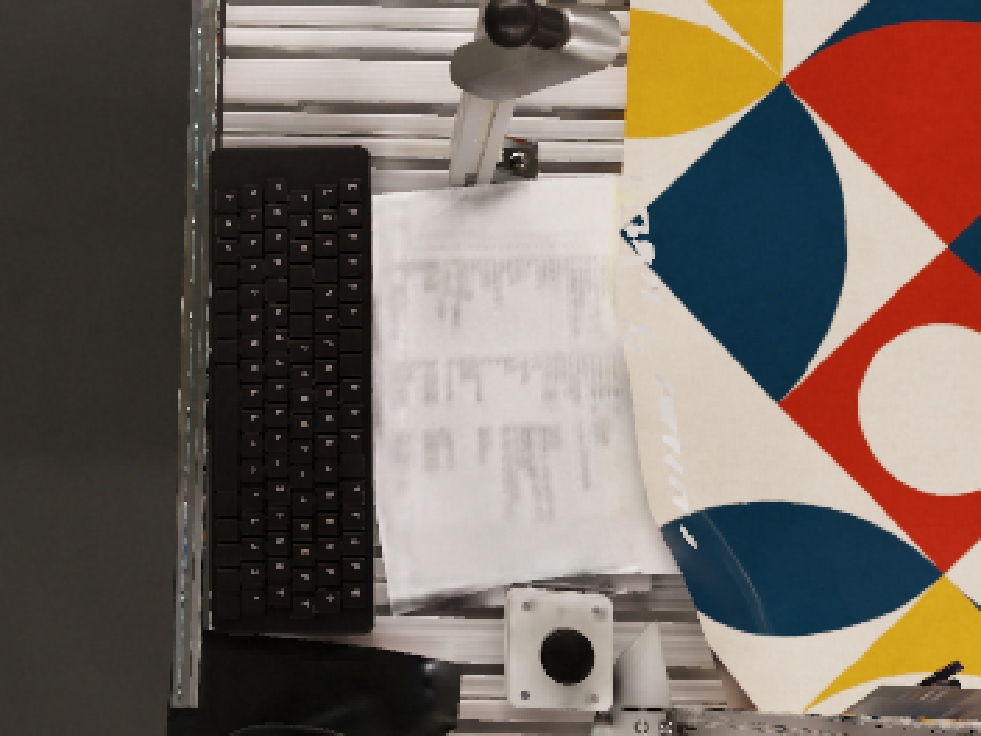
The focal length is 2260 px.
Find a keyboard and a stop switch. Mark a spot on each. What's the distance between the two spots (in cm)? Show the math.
Keyboard: pixel (288, 561), depth ≈ 156.6 cm
Stop switch: pixel (569, 648), depth ≈ 148.5 cm
Difference in the image plane ≈ 19.1 cm
Depth difference = 156.6 - 148.5 = 8.1 cm
Distance = √(difference in the image plane² + depth difference²) = √(19.1² + 8.1²) = 20.7 cm
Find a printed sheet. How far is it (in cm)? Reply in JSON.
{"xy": [536, 352], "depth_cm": 159.3}
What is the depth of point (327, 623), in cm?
156.2
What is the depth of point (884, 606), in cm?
157.6
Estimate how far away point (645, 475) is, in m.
1.560
